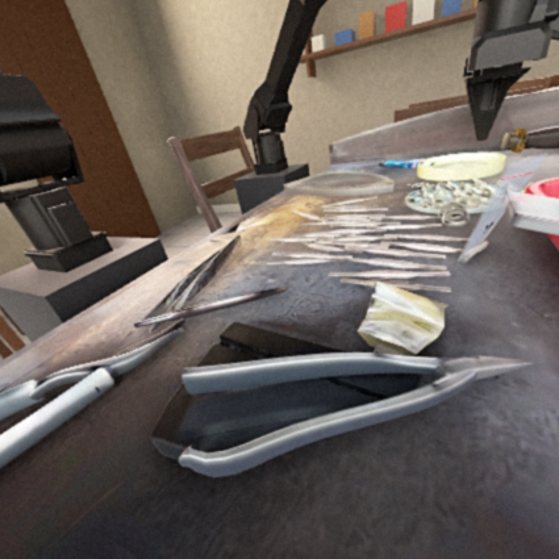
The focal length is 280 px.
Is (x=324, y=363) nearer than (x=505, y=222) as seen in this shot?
Yes

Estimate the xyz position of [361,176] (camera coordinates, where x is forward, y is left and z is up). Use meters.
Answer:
(0.440, -0.128, 0.153)

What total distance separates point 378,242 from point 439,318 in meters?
0.123

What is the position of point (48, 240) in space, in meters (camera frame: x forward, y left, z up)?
(0.320, 0.245, 0.039)

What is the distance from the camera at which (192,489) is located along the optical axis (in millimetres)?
94

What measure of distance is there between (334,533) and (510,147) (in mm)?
564

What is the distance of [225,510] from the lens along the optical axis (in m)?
0.086

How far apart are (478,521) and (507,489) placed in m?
0.014

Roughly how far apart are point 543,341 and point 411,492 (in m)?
0.095

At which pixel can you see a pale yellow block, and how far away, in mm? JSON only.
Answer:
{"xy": [396, 334], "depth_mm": 121}

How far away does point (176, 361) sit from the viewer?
0.155 m

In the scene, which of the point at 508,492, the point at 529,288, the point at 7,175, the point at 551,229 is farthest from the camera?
the point at 7,175

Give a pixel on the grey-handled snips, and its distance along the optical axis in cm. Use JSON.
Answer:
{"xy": [275, 442], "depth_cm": 8.2}

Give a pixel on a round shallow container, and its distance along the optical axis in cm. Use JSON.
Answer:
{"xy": [474, 162], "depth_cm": 42.6}

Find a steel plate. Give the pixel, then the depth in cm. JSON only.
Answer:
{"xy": [554, 216], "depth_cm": 13.1}

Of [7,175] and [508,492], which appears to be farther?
[7,175]

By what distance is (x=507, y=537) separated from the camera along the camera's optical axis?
67 mm

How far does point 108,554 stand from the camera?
8.3cm

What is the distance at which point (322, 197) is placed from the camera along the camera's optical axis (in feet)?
1.341

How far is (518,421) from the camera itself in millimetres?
92

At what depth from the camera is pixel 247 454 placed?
0.267 feet
